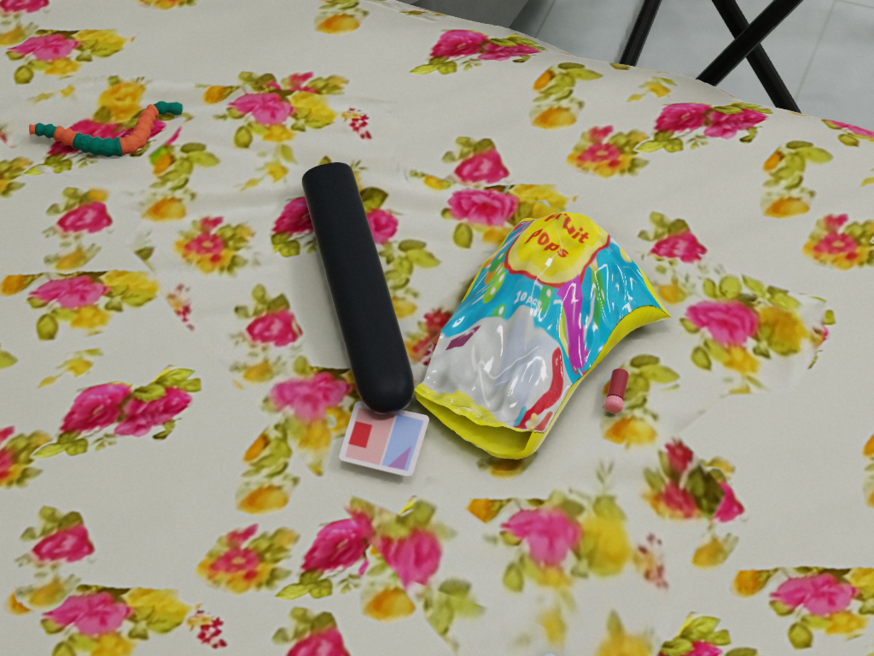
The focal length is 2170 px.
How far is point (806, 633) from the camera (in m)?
1.53
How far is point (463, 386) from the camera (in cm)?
163.6
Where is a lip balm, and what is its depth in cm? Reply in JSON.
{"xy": [615, 394], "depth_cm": 163.3}
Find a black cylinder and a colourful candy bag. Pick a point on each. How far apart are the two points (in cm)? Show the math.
Black cylinder: at (358, 319), depth: about 164.8 cm
Colourful candy bag: at (502, 360), depth: about 164.9 cm
Difference in the image plane: about 11.4 cm
Depth difference = 164.9 - 164.8 = 0.1 cm
Distance = sqrt(difference in the image plane^2 + depth difference^2) = sqrt(11.4^2 + 0.1^2) = 11.4 cm
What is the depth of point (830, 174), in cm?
179.8
